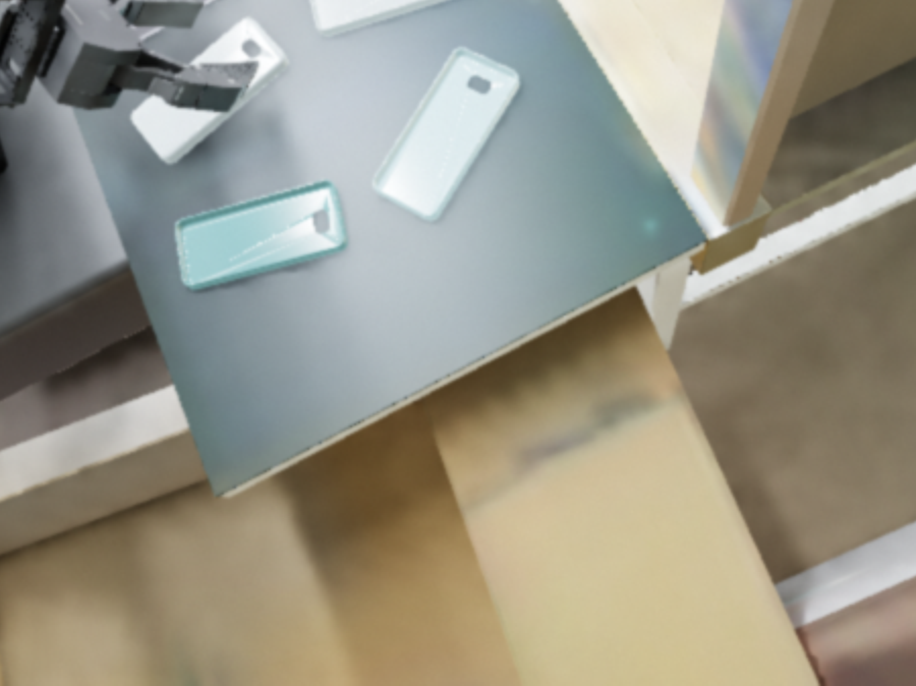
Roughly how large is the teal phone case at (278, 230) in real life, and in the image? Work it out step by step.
Physical span ≈ 13.9 cm
Endpoints: (179, 257), (341, 213)
Span in the image = √((341 − 179)² + (257 − 213)²) = 168 px
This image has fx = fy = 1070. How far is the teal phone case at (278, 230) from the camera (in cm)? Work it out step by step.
Depth = focal length × physical span / span in the image = 1070 × 13.9 / 168 = 88.5 cm
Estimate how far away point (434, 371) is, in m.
0.80
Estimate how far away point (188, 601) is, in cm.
113.7
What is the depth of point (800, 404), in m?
1.42
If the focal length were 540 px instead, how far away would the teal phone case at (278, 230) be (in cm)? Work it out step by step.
Depth = focal length × physical span / span in the image = 540 × 13.9 / 168 = 44.7 cm
